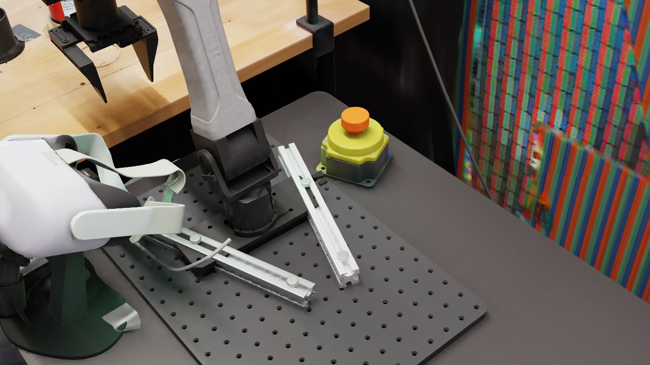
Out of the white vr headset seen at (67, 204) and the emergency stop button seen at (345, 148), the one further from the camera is the emergency stop button.
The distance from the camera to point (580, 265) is 98.4 cm.
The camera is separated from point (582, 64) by 147.2 cm.
